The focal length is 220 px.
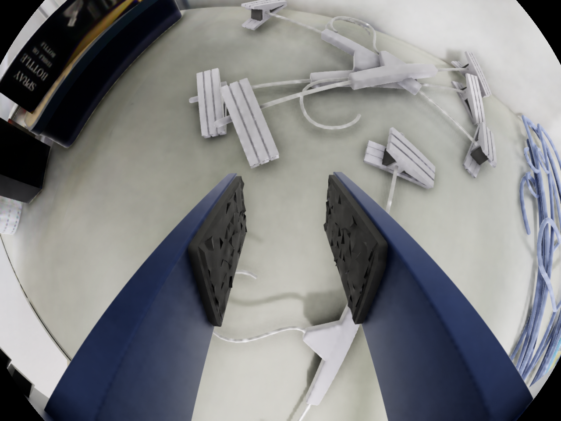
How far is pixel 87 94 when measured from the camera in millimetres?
157

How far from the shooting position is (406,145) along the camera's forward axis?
0.402ft

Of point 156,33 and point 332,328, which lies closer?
point 332,328

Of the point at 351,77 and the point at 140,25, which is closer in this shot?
the point at 351,77

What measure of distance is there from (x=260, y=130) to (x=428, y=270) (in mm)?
111

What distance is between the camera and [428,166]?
0.428ft

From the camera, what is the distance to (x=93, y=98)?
0.167 m

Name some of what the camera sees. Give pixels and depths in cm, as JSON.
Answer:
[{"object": "dark blue box", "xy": [61, 101], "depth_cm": 12.2}, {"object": "blue hanger", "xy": [521, 190], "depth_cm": 12.6}, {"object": "light grey clip assembly", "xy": [321, 341], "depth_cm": 10.7}]

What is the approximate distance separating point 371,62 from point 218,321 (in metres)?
0.193

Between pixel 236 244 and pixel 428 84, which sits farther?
pixel 428 84

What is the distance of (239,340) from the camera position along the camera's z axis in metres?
0.109

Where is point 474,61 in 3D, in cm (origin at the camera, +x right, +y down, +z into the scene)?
(20.9, -16.1, 12.7)

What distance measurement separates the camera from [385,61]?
0.425ft

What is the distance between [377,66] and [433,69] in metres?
0.056

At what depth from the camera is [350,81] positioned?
0.421 ft

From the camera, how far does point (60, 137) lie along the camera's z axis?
15.0 cm

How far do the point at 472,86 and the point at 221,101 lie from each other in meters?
0.240

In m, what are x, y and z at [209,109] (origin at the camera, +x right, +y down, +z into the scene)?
(-0.052, -0.075, 0.144)
